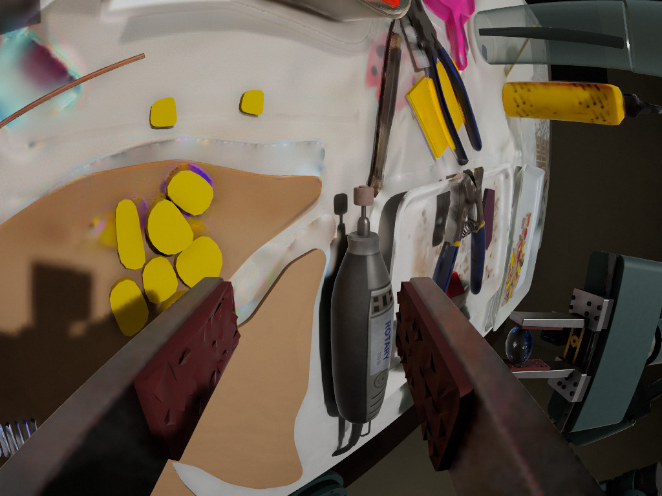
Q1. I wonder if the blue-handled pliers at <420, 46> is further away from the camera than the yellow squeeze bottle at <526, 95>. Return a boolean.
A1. False

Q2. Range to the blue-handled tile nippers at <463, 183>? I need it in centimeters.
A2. 27.2

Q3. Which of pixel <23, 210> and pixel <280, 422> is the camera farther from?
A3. pixel <280, 422>

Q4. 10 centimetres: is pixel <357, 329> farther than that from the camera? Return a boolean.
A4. True

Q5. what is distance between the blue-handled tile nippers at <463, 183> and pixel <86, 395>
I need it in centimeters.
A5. 29.8

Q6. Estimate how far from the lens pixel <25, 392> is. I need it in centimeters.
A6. 9.8

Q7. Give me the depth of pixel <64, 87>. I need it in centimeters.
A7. 9.3

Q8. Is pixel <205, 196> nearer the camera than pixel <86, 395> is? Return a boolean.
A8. False

